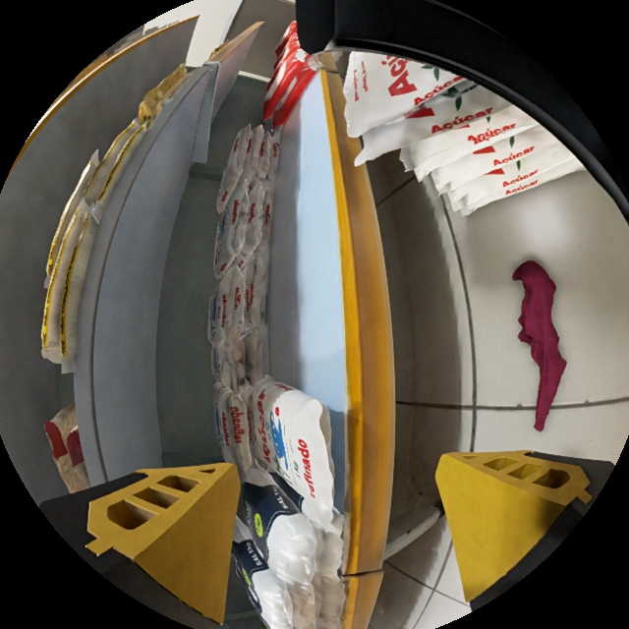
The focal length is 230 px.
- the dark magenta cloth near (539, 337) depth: 7.3 inches
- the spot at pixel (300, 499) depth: 8.7 inches
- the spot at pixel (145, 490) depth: 1.4 inches
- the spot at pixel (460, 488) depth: 2.1 inches
